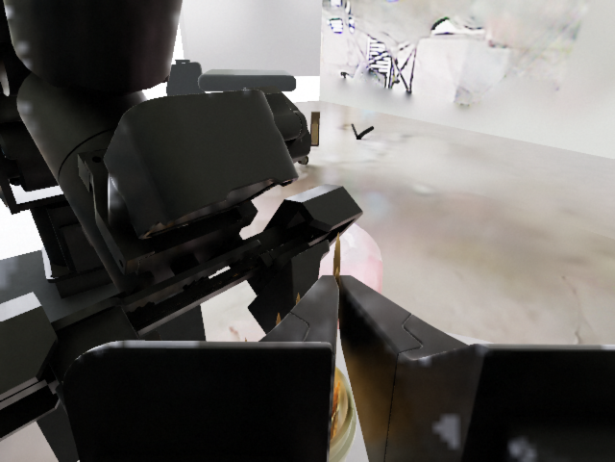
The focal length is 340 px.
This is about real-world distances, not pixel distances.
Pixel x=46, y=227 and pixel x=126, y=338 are 21.3 centimetres apart.
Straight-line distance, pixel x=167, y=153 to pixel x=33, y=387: 9.1 centimetres.
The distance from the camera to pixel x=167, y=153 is 8.9 centimetres.
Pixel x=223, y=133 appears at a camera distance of 9.9 centimetres.
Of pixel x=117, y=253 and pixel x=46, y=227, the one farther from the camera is pixel x=46, y=227.
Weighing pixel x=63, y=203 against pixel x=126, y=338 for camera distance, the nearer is pixel x=126, y=338.
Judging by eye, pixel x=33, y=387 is 11.2 centimetres from the camera.
